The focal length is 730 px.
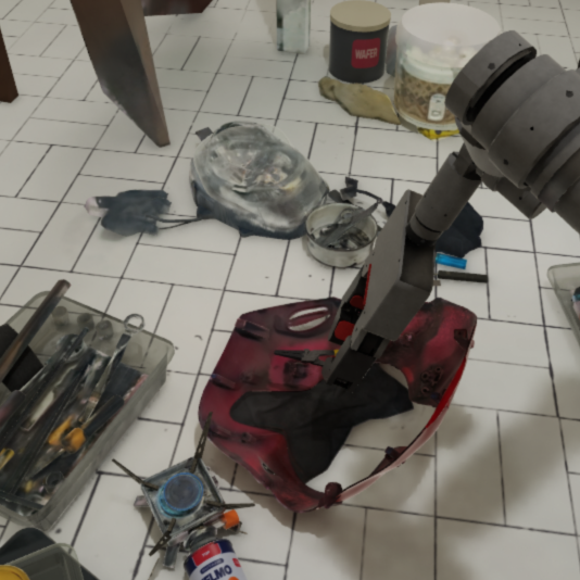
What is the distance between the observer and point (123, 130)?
1.769 meters

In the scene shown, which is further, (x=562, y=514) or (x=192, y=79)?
(x=192, y=79)

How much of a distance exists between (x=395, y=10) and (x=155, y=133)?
1003mm

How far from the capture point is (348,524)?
3.534ft

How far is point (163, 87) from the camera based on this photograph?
191.3 cm

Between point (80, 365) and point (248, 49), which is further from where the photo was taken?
point (248, 49)

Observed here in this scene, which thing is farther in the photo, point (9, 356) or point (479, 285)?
point (479, 285)

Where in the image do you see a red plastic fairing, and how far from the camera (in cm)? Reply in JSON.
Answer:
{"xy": [235, 374], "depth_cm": 121.0}

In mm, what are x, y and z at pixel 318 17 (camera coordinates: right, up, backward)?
(89, 842, -2213)

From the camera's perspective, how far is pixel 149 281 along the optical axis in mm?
1413

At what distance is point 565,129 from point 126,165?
133.4 cm

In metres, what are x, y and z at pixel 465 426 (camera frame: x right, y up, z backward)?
(0.282, -0.217, -1.189)

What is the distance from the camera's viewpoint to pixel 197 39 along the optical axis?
210.3cm

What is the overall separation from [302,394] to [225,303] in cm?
25.3

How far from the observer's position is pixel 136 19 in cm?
159.2

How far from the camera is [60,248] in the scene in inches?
58.18

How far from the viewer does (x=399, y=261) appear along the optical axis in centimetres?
87.4

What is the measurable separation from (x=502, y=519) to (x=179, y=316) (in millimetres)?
641
